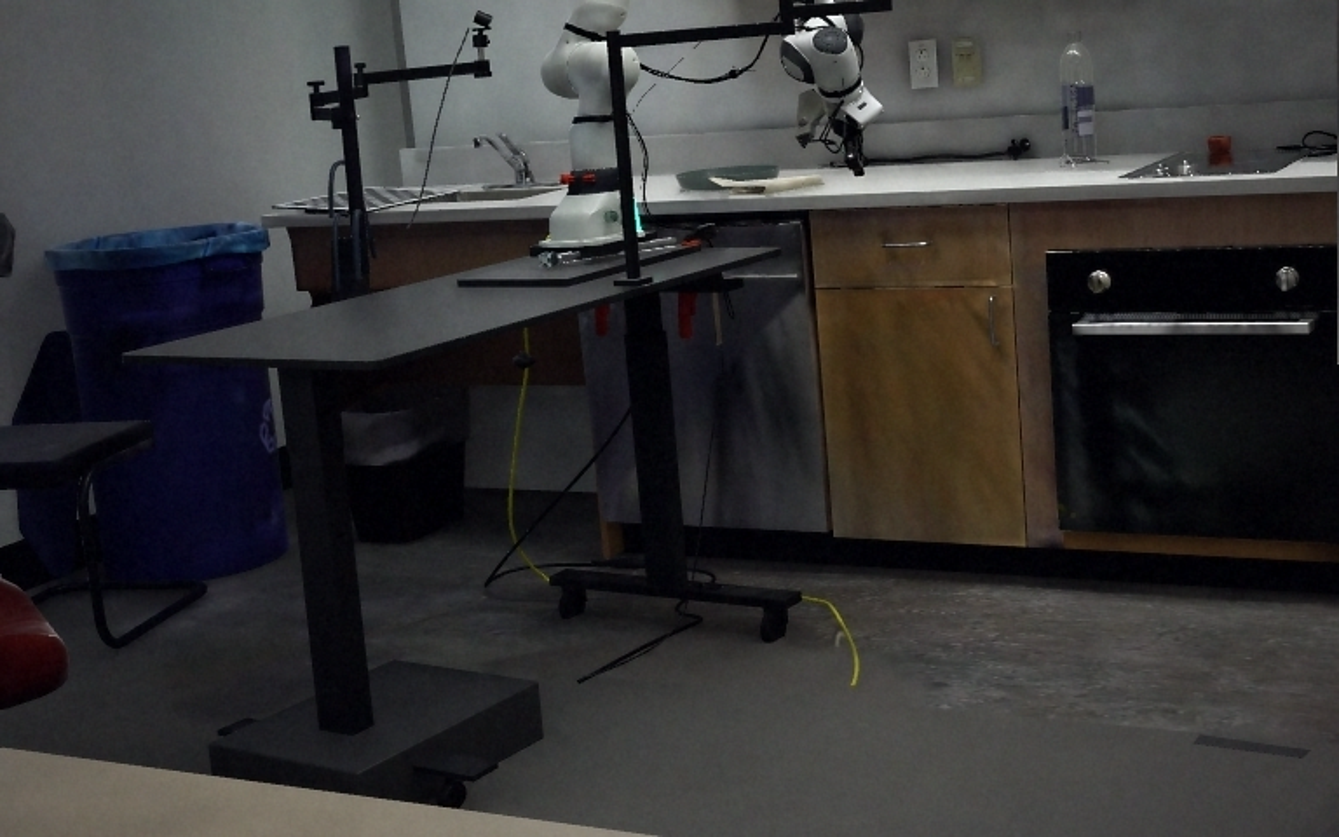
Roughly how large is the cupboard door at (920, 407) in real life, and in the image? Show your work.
Physical size ≈ 56.3 cm
Opposite edges: (914, 288), (928, 541)
Size in the image = √((928 - 914)² + (541 - 288)²) = 253 px
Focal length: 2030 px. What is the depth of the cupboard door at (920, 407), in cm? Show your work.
Distance from the camera = focal length × physical size / size in the image = 2030 × 56.3 / 253 = 451.7 cm
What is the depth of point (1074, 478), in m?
4.25
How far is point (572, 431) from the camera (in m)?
5.59
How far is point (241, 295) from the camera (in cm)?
501.7
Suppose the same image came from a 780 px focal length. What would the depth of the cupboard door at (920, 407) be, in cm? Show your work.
Distance from the camera = focal length × physical size / size in the image = 780 × 56.3 / 253 = 173.6 cm
